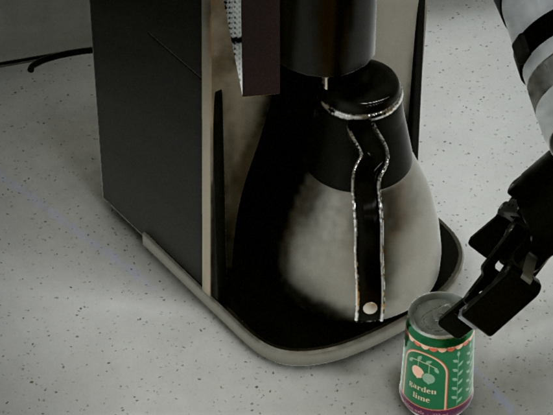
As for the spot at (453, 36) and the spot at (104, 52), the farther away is the spot at (453, 36).
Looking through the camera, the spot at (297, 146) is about 2.0 m away.
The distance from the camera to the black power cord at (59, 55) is 2.1 m.
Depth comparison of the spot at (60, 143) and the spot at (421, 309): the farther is the spot at (60, 143).
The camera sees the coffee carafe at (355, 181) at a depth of 1.8 m.
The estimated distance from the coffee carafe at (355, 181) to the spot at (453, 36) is 0.5 m.
